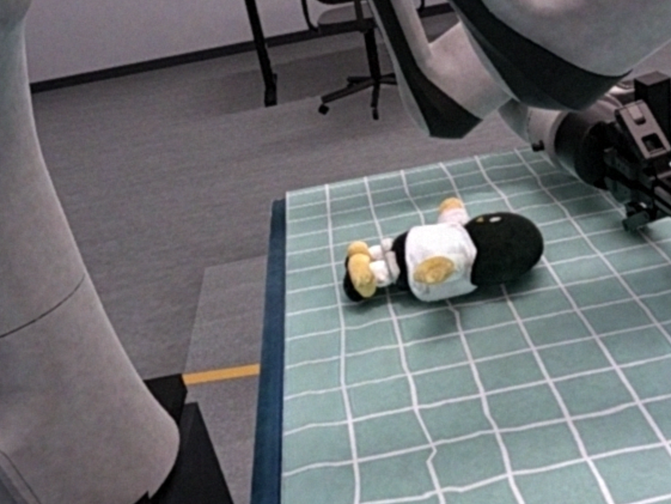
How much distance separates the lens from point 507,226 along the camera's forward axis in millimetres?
605

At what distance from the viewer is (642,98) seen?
68.3 cm

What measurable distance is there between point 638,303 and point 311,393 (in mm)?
267

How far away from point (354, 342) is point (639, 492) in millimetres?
254

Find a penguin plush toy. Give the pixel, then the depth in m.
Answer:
[446, 248], 0.605 m

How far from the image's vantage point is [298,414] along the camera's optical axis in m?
0.532

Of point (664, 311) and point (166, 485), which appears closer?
point (166, 485)

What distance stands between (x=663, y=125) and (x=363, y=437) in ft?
1.433

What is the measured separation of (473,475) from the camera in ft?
1.462

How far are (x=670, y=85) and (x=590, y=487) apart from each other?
16.71 inches

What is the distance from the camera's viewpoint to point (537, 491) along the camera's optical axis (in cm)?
42.4

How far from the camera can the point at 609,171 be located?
0.662 m

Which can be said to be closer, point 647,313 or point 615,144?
point 647,313

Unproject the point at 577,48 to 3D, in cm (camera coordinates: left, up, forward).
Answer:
(-11.5, 9.7, 33.8)

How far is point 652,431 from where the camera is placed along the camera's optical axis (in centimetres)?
44.5

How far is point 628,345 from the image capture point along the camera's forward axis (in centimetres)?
52.3

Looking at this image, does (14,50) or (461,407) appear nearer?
(14,50)

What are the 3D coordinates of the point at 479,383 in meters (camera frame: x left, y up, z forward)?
(-0.104, -0.095, 0.520)
